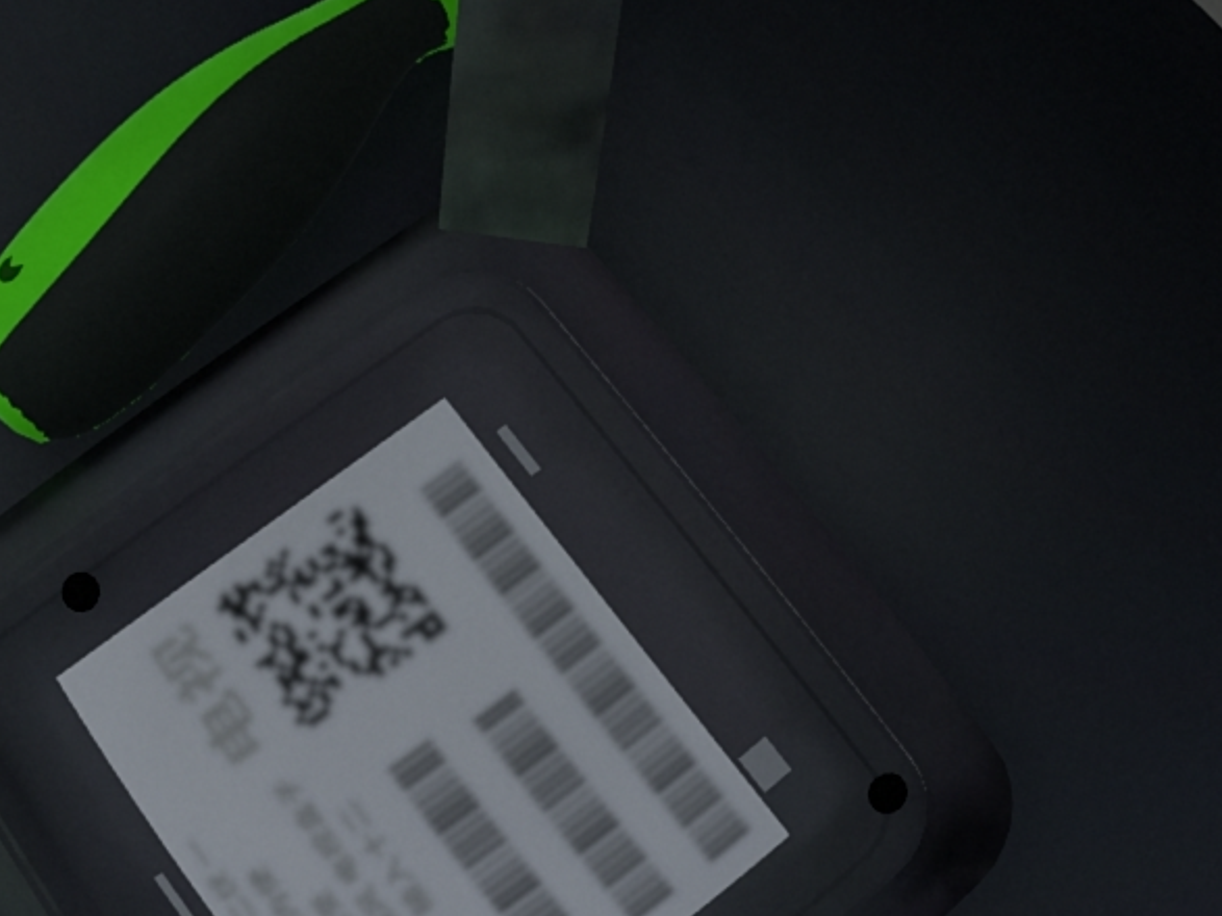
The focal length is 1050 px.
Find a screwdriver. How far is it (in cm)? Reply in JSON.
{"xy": [134, 209], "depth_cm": 12.4}
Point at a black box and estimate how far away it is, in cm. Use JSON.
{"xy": [467, 517], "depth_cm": 10.7}
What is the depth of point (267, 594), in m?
0.105
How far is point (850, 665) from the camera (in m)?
0.106
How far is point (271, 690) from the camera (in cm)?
10.2
